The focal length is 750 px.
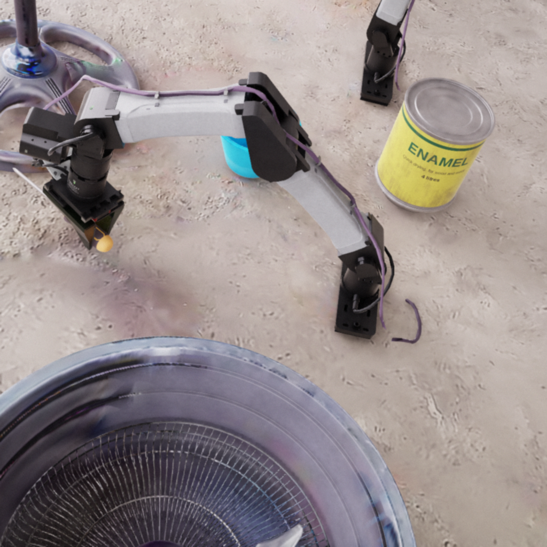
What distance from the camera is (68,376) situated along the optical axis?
953mm

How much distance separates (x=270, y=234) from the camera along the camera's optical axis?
138.3 centimetres

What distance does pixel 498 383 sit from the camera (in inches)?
50.47

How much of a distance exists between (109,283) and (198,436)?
324mm

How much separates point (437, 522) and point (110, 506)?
477mm

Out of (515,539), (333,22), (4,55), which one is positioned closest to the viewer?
(515,539)

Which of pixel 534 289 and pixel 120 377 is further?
pixel 534 289

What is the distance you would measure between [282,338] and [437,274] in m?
0.343

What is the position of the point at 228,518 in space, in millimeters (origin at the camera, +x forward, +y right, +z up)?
(1056, -64, -345)

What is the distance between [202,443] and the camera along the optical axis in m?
1.112

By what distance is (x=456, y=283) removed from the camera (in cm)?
139.8

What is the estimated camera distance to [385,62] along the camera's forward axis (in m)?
1.646

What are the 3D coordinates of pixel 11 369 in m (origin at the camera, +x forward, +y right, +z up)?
(1.131, -0.395, -0.145)

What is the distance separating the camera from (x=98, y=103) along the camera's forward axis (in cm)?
103.2

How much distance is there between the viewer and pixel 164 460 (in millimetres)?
1089

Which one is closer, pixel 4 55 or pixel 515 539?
pixel 515 539

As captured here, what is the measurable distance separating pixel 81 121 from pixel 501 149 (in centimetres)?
99.2

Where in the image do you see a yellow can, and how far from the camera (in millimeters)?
[423, 184], 1399 millimeters
